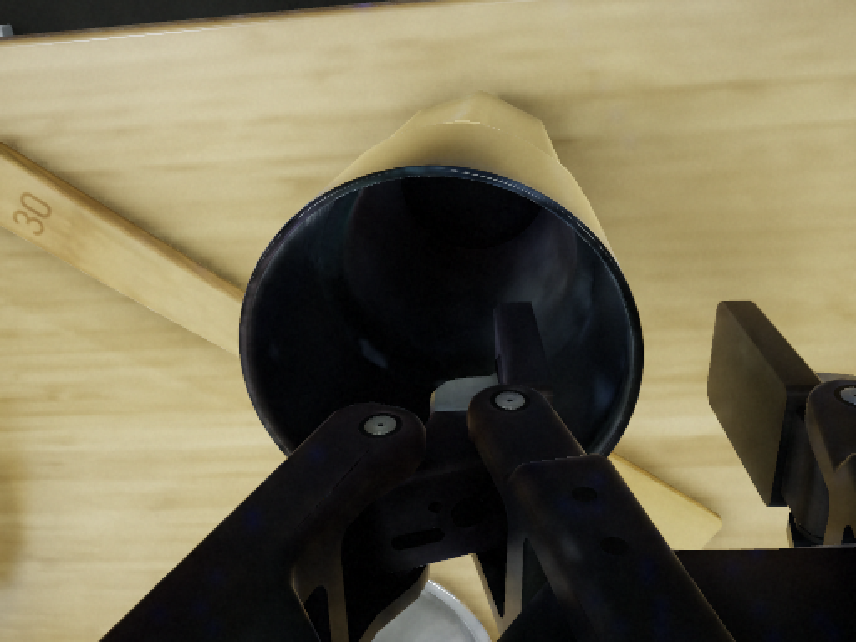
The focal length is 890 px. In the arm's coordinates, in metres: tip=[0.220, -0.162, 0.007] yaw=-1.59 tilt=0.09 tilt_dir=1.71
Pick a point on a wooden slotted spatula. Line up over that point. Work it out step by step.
Wooden slotted spatula: pixel (208, 293)
Where the gripper would land: (611, 307)
Gap right in the picture: about -0.124 m
Gap up in the picture: about -0.040 m
Picture right, in the arm's axes = (cos(yaw), sin(yaw)) = (cos(-1.59), sin(-1.59)) = (-0.019, -1.000)
Picture up, in the arm's axes = (-sin(yaw), cos(yaw)) = (1.000, -0.019)
Move = gap right * picture right + gap up * picture up = -0.124 * (-0.019, -1.000) + (-0.040) * (1.000, -0.019) = (-0.038, 0.125) m
Target = tip + move = (0.220, -0.162) + (-0.038, 0.125) = (0.182, -0.037) m
Length of the move = sqrt((-0.038)^2 + 0.125^2) = 0.131 m
Already lined up (within 0.02 m)? 0.131 >= 0.02, so no
